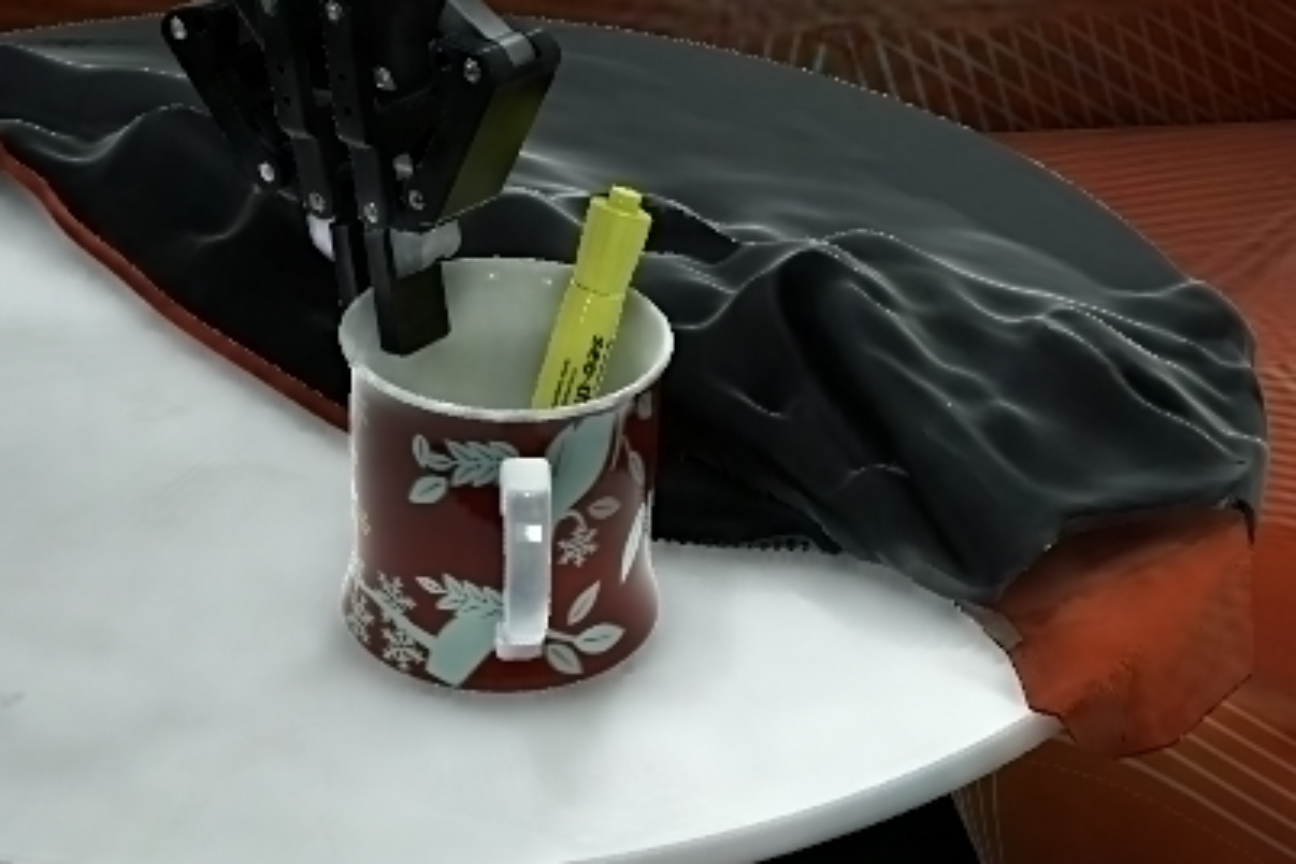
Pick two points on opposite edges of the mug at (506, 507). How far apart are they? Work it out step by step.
Actual size: about 12.9 cm
Opposite edges: (506, 257), (506, 693)
Size in pixels = 693 - 257 = 436 px
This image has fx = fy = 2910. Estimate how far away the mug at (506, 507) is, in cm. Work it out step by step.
Distance = focal length * actual size / size in pixels = 2910 * 12.9 / 436 = 86.1 cm
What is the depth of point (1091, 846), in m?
1.256
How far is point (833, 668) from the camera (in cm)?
84.4
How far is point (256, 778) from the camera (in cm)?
77.7
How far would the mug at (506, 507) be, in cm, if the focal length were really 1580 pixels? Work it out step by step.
Distance = focal length * actual size / size in pixels = 1580 * 12.9 / 436 = 46.7 cm
